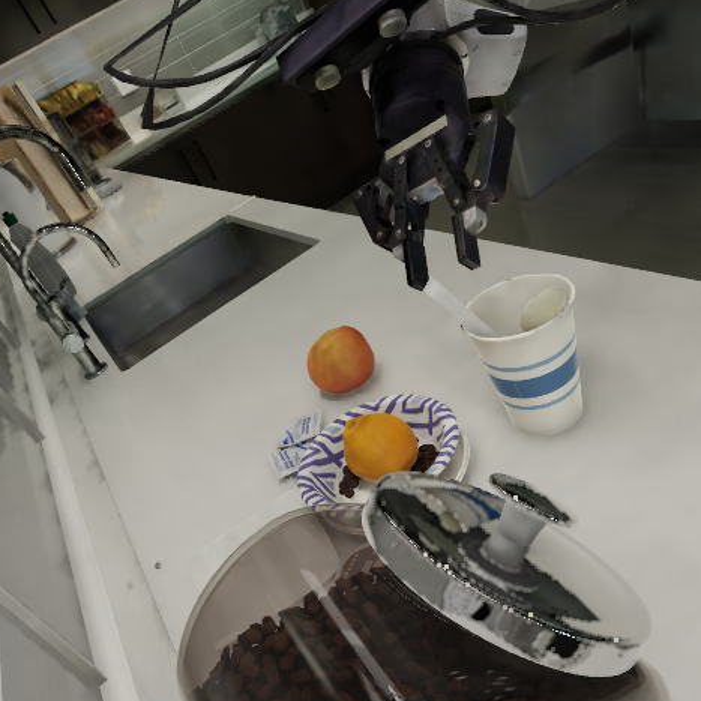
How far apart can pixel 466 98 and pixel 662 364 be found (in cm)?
27.5

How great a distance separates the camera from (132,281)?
1515mm

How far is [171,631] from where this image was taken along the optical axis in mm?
526

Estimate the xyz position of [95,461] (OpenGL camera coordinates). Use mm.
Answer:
(-330, -144, -809)

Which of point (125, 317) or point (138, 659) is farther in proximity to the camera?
point (125, 317)

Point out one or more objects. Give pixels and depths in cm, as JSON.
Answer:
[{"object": "red orange fruit", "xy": [342, 371], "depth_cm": 69.3}]

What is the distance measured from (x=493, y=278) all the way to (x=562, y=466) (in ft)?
1.126

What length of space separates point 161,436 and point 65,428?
115 millimetres

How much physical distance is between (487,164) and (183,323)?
116.3 cm

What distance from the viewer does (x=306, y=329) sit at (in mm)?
898

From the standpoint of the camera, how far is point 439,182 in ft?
1.622

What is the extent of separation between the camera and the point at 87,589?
0.455 metres

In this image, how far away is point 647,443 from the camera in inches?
19.41

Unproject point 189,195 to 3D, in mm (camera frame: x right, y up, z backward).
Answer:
(-475, 446, -1940)

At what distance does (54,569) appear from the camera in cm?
44.5

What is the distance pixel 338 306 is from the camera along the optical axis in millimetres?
915

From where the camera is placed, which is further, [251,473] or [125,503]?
[125,503]
